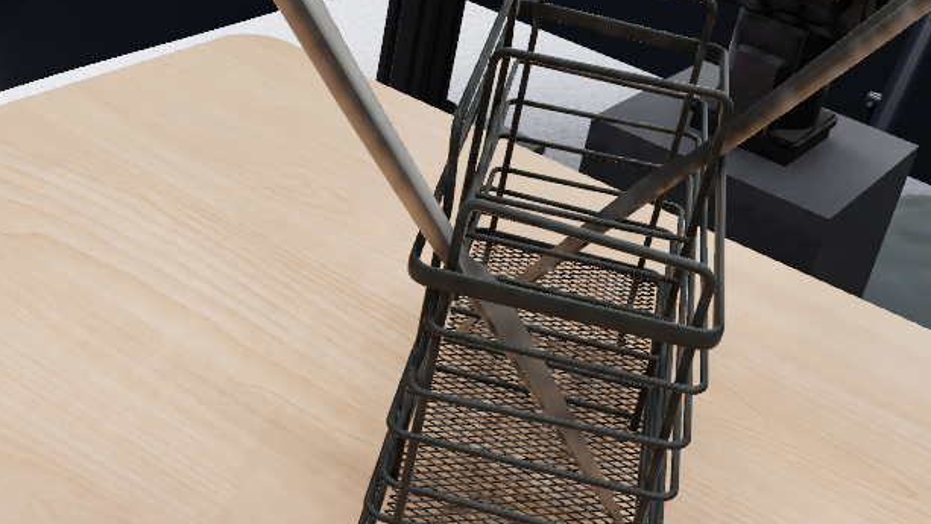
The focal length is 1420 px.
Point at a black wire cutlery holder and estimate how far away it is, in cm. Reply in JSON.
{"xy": [655, 400], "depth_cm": 46.4}
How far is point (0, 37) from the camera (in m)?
1.582
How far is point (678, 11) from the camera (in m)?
1.970
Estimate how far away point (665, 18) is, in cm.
198.5
